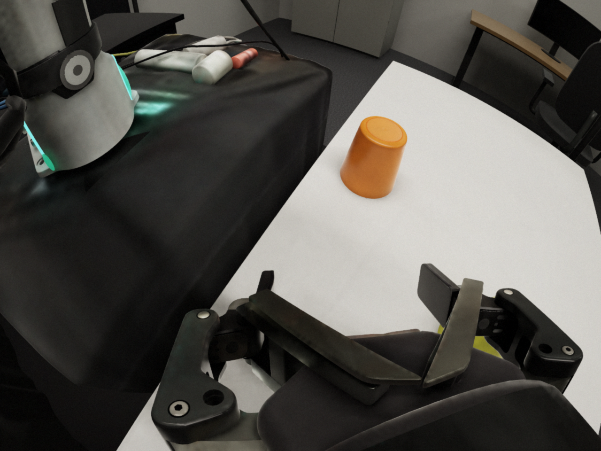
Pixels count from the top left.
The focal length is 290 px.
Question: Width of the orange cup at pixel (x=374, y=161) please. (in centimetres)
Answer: 7

